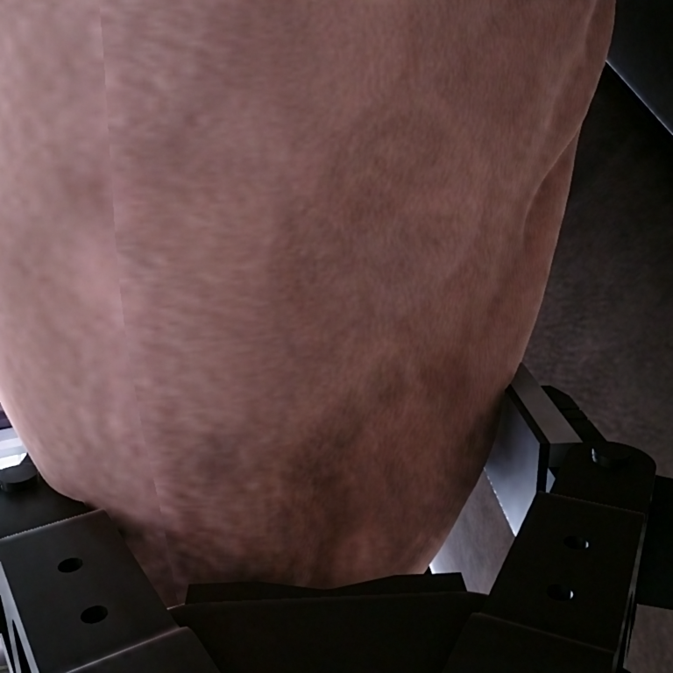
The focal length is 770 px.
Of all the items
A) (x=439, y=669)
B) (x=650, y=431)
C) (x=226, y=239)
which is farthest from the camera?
(x=650, y=431)

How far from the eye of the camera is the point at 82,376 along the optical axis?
94mm

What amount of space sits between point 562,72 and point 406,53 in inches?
1.66

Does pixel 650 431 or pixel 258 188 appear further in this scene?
pixel 650 431

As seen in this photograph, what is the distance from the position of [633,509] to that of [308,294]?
0.049 m

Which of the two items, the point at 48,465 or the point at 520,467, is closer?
the point at 48,465

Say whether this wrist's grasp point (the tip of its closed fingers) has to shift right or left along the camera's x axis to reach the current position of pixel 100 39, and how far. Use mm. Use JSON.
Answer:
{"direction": "left", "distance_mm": 23}

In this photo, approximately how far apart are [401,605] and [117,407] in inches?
1.62

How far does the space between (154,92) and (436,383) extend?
58mm

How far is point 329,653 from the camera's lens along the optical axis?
2.96 inches

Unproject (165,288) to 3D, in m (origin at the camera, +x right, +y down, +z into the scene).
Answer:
(-0.021, -0.006, 0.094)

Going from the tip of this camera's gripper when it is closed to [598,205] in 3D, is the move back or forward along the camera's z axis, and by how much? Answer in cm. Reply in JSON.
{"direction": "forward", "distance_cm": 21.4}

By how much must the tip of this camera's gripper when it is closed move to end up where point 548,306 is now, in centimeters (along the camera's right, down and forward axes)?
(10.2, -2.9, 20.5)

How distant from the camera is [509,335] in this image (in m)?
0.134

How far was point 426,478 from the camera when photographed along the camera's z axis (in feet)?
0.388

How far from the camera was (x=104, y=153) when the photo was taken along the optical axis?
92mm

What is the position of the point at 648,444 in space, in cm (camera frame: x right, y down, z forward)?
(12.0, 4.2, 29.7)

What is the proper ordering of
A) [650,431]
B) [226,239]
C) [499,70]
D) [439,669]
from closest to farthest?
[439,669] → [226,239] → [499,70] → [650,431]

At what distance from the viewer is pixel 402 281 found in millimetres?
111

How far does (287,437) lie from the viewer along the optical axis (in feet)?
0.327

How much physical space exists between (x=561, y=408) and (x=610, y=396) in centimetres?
19.4

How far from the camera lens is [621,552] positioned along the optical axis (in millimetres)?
80

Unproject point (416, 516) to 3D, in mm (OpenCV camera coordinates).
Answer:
(12, 27, 117)

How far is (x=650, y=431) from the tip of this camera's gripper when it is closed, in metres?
0.194

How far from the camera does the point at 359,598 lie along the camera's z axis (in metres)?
0.083

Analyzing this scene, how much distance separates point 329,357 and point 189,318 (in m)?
0.019

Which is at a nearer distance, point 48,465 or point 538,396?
point 48,465
